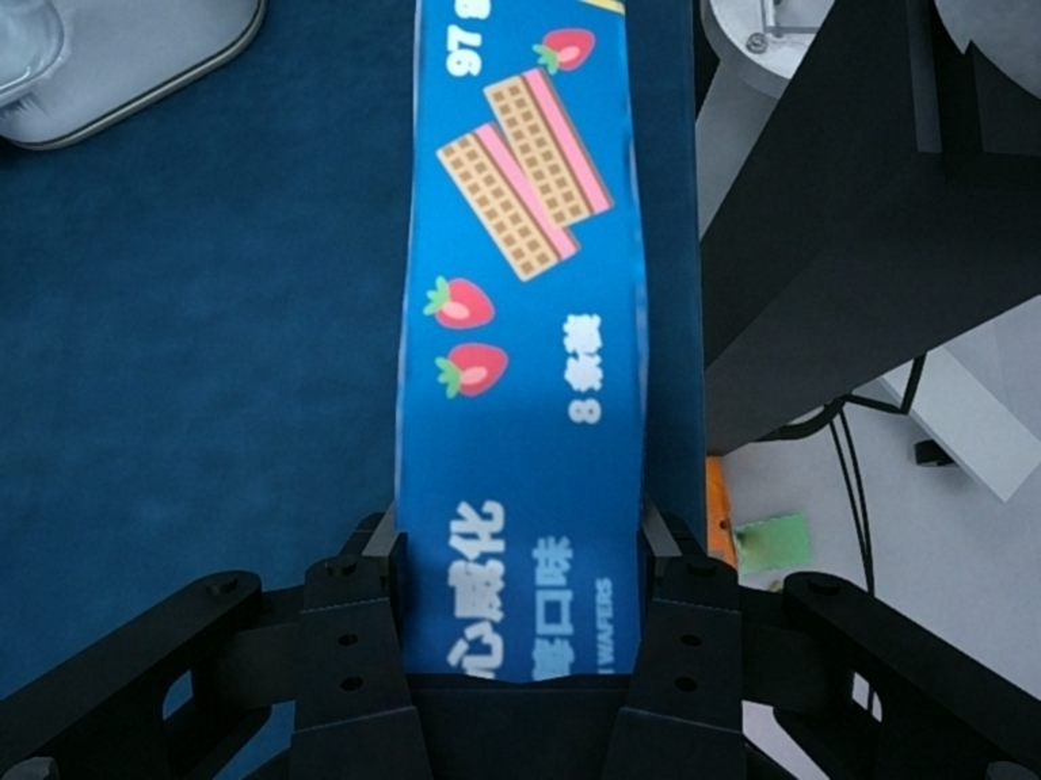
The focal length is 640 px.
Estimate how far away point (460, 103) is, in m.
0.150
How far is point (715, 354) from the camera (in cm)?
53.5
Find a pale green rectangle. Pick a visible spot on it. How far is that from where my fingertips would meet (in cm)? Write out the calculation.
Where the fingertips would meet: pixel (522, 538), depth: about 15.0 cm
Pale green rectangle: pixel (754, 543), depth: about 88.7 cm
Ahead = object depth - fingertip depth = 88.7 - 15.0 = 73.7 cm
Right of the fingertips: about 32.6 cm
Down from the fingertips: about 18.0 cm
Total distance = sqrt(ahead^2 + right^2 + down^2) = sqrt(73.7^2 + 32.6^2 + 18.0^2) = 82.6 cm
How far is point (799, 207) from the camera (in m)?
0.380
